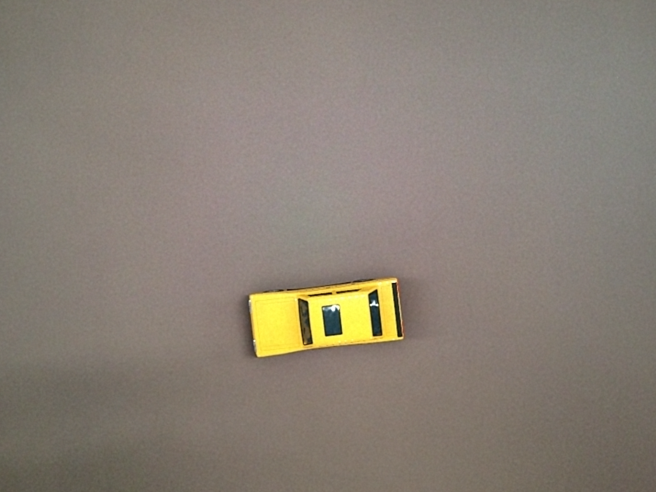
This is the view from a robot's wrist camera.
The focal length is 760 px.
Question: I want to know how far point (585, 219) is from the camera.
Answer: 589 mm.

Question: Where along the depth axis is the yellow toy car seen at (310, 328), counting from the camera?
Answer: The depth is 538 mm.

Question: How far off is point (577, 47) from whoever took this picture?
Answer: Point (577, 47) sits about 582 mm away.

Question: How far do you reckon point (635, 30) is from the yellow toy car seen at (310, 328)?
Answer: Around 335 mm, point to point.

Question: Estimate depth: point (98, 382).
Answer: 566 mm or so.

